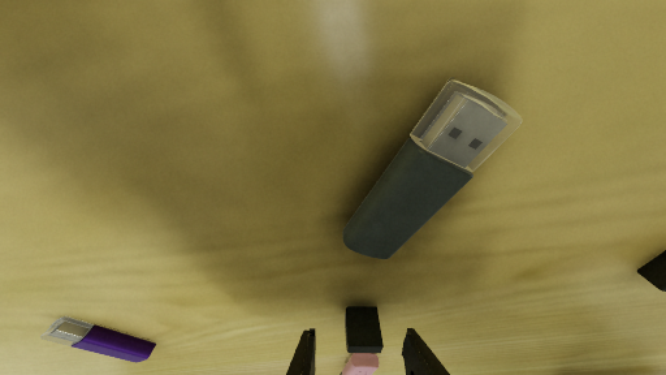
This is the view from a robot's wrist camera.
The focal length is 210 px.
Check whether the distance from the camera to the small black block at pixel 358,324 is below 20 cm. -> Yes.
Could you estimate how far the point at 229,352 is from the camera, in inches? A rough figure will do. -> 6 in.
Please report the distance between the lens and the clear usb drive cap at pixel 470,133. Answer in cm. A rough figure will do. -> 4 cm.
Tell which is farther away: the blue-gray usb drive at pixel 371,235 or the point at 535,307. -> The point at 535,307.
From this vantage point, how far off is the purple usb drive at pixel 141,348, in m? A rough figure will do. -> 0.13 m.
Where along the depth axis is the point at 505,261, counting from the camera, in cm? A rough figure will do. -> 9 cm.
